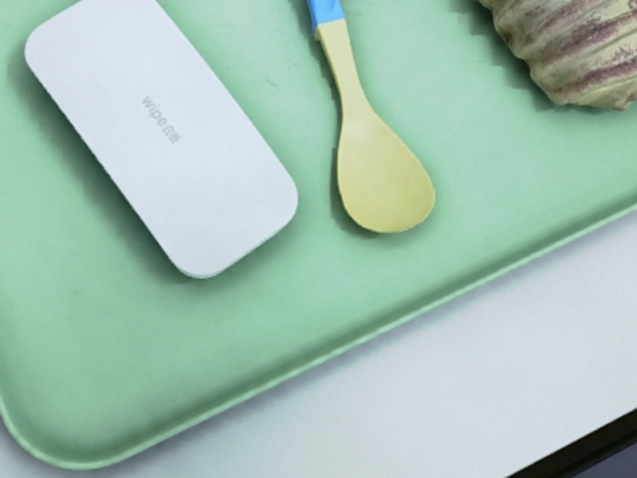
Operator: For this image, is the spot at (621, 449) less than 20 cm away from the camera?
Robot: No.
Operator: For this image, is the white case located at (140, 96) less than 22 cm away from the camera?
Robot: No.
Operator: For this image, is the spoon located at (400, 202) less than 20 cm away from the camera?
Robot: No.
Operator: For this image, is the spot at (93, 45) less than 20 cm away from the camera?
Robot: No.
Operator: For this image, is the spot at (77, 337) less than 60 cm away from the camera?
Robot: Yes.
